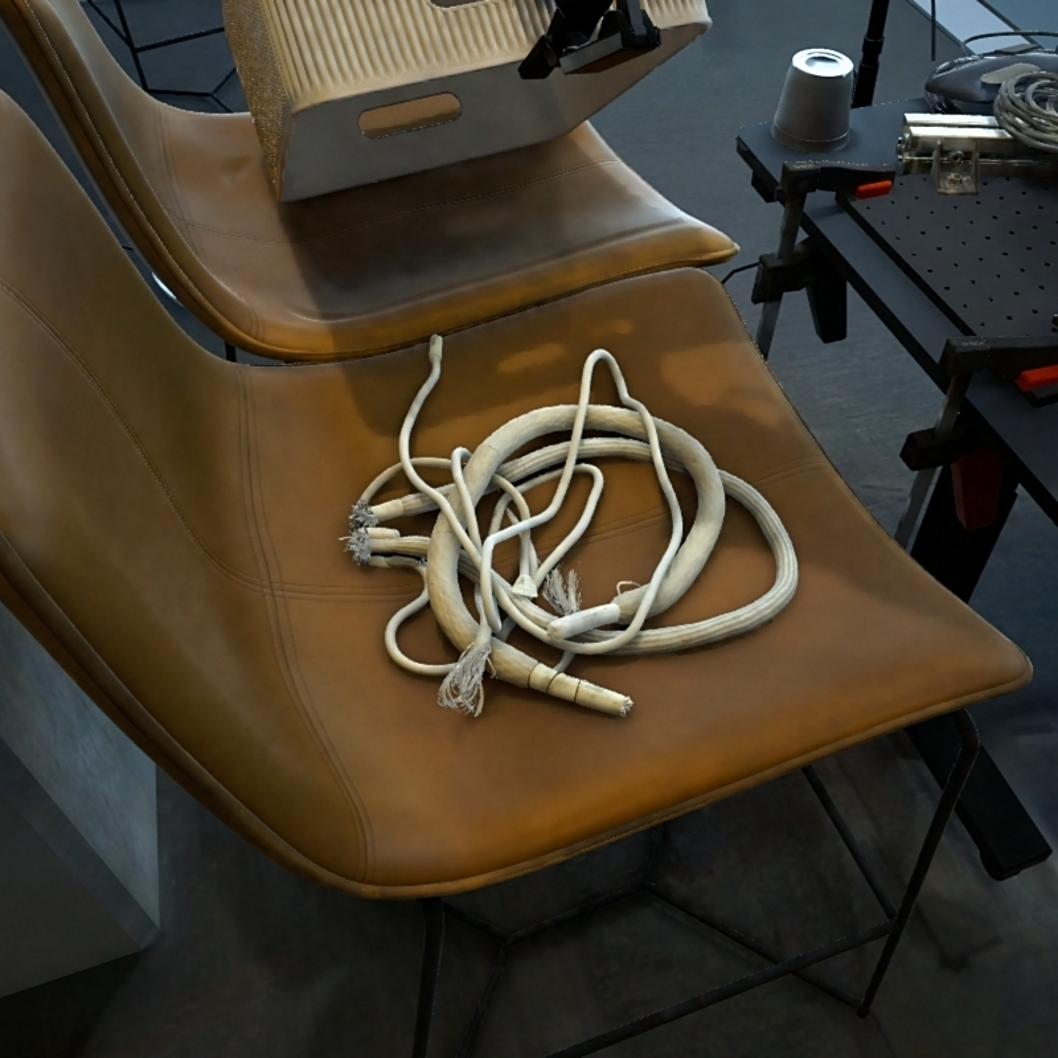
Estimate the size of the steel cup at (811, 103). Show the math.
Physical span ≈ 9.4 cm
Endpoints: (808, 153), (815, 50)
Span in the image = √((815 − 808)² + (153 − 50)²) = 103 px
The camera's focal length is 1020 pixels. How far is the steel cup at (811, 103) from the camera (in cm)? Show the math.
Distance = focal length × physical span / span in the image = 1020 × 9.4 / 103 = 93.1 cm
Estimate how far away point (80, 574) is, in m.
0.339
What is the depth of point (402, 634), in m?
0.640
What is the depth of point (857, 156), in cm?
99.4
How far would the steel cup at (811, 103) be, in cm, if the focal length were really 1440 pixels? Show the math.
Distance = focal length × physical span / span in the image = 1440 × 9.4 / 103 = 131.4 cm
